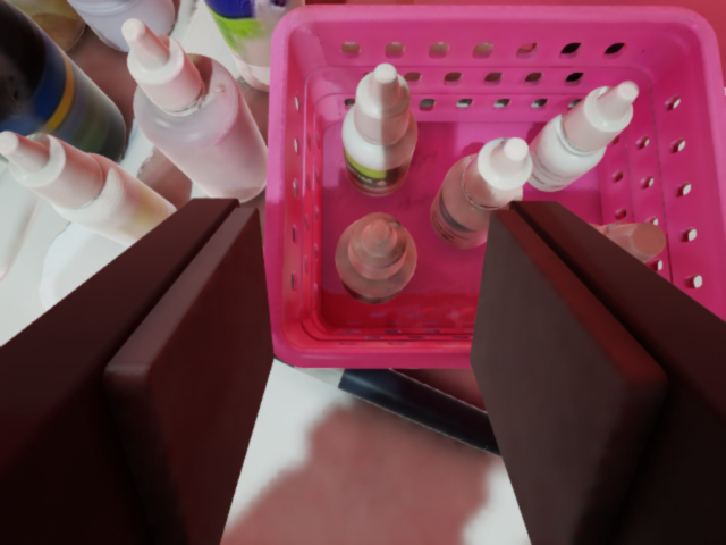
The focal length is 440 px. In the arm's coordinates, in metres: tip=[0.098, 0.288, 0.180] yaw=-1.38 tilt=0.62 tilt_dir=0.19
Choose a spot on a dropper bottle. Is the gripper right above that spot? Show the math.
Dropper bottle: pixel (390, 170)
Spot straight below the gripper: (364, 323)
Offset right in the picture: about 0.009 m
Offset up in the picture: about 0.057 m
Picture right, in the arm's axes = (cos(yaw), sin(yaw)) = (cos(-1.38), sin(-1.38)) = (0.190, -0.982)
Picture up, in the arm's axes = (-sin(yaw), cos(yaw)) = (0.982, 0.190)
Move = offset right * picture right + offset up * picture up = 0.009 * (0.190, -0.982) + 0.057 * (0.982, 0.190) = (0.058, 0.002) m
Target = tip + move = (0.098, 0.288) + (0.058, 0.002) = (0.156, 0.290) m
Length of the move = sqrt(0.058^2 + 0.002^2) = 0.058 m
Lined up (within 0.02 m)? 0.058 >= 0.02, so no
